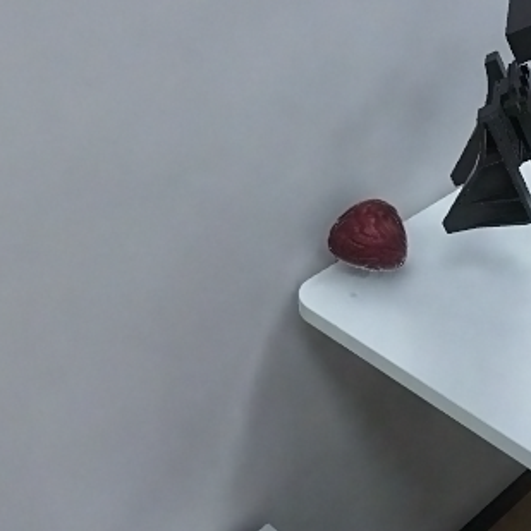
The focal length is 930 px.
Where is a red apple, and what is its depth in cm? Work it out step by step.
Position in the image: (377, 246)
Edges: (328, 235), (406, 235)
Size in pixels = 406 - 328 = 78 px
Physical size ~ 7.0 cm
Distance from the camera = focal length * physical size / size in pixels = 930 * 7.0 / 78 = 83.5 cm
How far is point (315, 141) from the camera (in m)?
0.802
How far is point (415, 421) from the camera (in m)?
1.171
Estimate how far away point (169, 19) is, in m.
0.640
